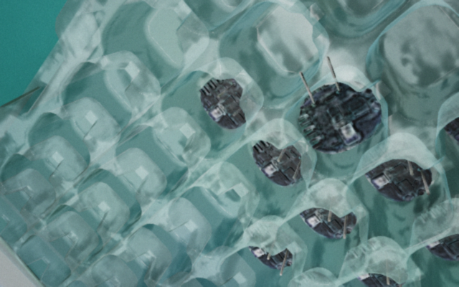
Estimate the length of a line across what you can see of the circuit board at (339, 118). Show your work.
Real size: about 2.4 cm
Edge pixels: (300, 109), (378, 128)
Size in the image = sqrt((378 - 300)^2 + (128 - 109)^2) = 80 px
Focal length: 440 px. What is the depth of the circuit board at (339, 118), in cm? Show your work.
Depth = focal length * real size / size in the image = 440 * 2.4 / 80 = 13.2 cm
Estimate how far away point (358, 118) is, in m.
0.132
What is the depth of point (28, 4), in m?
0.194
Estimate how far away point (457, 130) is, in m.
0.145
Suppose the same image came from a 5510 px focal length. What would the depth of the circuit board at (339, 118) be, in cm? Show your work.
Depth = focal length * real size / size in the image = 5510 * 2.4 / 80 = 165.3 cm
